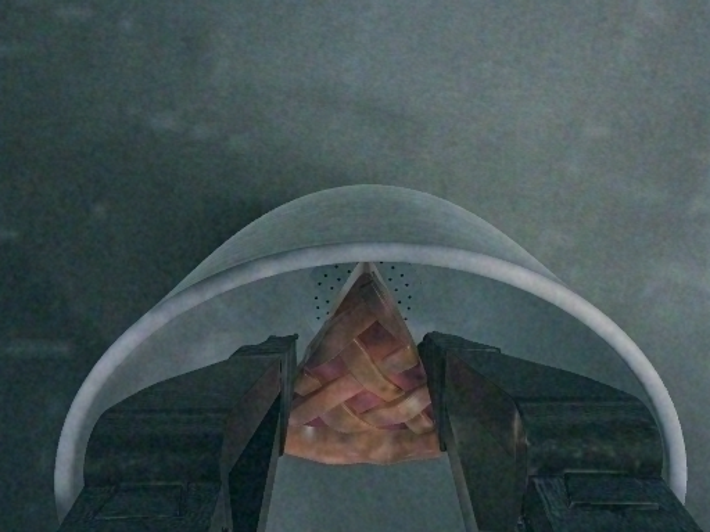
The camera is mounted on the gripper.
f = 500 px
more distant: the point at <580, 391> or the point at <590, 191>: point at <590, 191>
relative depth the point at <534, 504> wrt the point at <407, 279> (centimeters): -12.3
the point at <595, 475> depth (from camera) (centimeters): 7.1
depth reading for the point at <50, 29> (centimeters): 16.6
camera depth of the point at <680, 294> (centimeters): 20.1
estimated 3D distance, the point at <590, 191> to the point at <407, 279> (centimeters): 7.5
